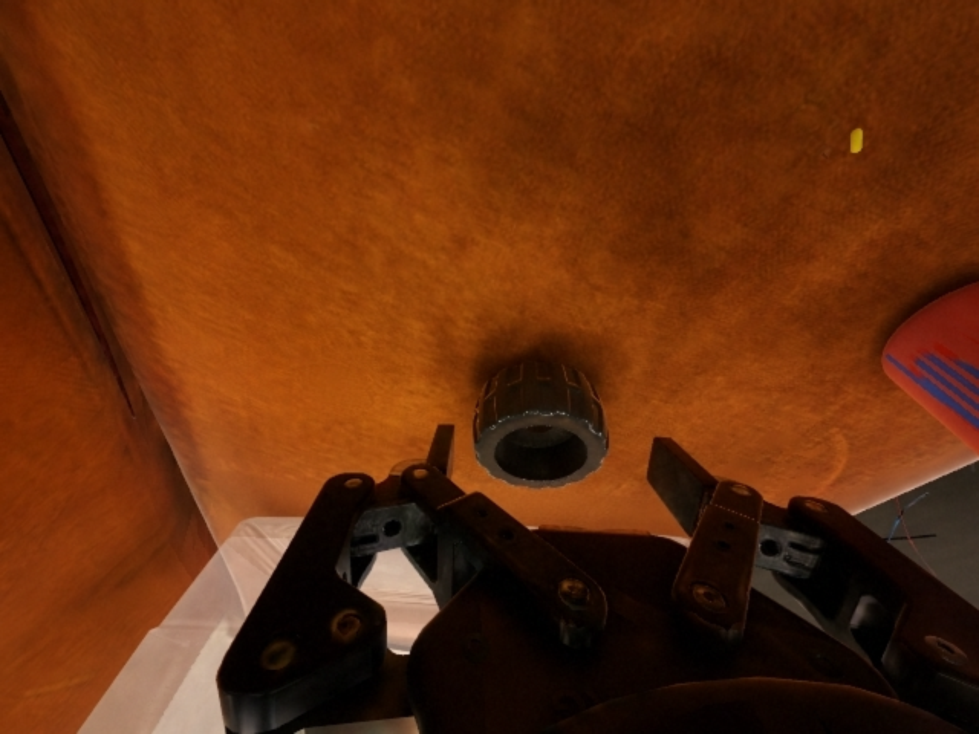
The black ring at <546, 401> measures 5.6 centimeters across.
